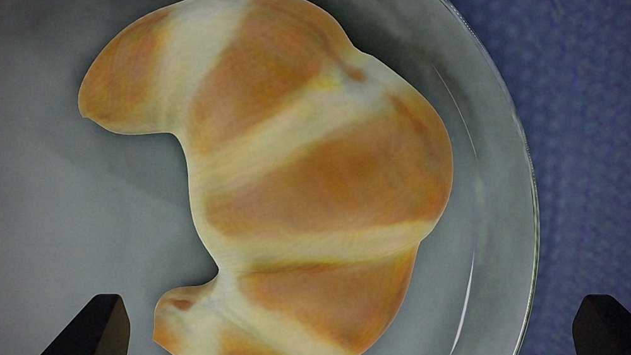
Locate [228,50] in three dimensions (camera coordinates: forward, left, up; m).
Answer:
(0.130, 0.019, 0.027)

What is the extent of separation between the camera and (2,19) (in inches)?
5.89

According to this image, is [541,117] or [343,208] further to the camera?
[541,117]

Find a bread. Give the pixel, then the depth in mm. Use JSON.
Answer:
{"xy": [345, 218], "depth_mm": 130}

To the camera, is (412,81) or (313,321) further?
(412,81)

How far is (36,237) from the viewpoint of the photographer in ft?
0.524

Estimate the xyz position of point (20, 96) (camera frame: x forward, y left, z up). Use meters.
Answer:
(0.153, 0.075, 0.021)

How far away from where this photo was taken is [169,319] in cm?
15.3

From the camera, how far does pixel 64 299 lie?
0.163m

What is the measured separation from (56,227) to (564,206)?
0.476 ft

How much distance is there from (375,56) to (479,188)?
48mm

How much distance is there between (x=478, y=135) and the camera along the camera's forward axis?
0.545 feet

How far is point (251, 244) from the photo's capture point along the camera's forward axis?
132 millimetres

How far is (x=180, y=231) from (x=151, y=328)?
0.029 m

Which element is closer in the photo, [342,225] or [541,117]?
[342,225]

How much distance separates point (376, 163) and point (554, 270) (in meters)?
0.088

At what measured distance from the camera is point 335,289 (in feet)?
0.458

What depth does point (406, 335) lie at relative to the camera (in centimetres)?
17.9
